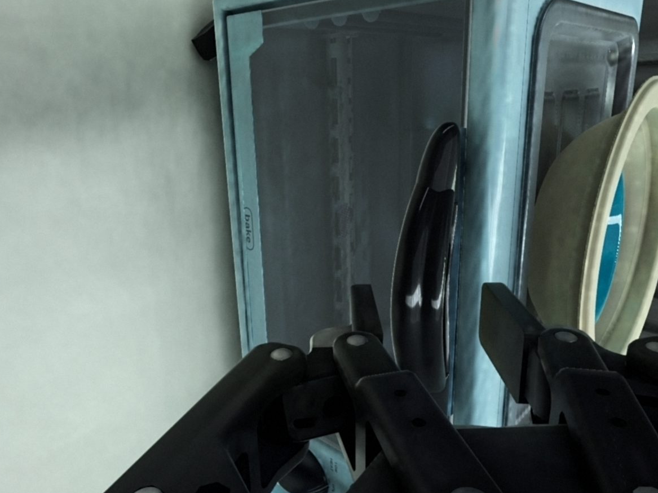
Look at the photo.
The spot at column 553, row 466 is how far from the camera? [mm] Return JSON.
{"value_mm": 88}
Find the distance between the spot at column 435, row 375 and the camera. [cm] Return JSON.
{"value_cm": 21.5}
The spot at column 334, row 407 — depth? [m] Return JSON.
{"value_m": 0.122}
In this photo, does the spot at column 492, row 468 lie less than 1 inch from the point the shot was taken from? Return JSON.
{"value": false}
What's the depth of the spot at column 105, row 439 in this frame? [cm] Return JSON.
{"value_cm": 32.0}
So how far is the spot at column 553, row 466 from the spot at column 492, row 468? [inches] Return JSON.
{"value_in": 0.4}
